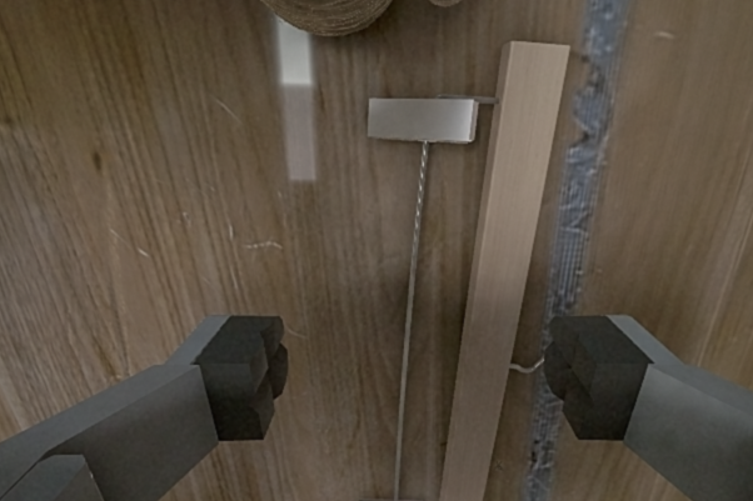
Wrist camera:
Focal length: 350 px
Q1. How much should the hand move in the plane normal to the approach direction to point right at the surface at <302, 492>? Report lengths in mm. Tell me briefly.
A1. You'd move 75 millimetres left and 225 millimetres down.

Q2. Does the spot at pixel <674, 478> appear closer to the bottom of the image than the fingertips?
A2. Yes.

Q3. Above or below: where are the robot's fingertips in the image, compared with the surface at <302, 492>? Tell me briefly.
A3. The robot's fingertips appear above the surface at <302, 492> in the image.

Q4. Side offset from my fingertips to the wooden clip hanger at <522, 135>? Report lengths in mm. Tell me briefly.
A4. Something like 56 millimetres right.

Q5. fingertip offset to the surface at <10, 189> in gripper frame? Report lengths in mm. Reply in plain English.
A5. 210 millimetres left, 7 millimetres up and 118 millimetres forward from the fingertips.

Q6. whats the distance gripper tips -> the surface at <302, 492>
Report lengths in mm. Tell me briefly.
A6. roughly 263 millimetres

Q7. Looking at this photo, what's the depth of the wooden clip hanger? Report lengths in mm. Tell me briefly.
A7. Around 166 millimetres.

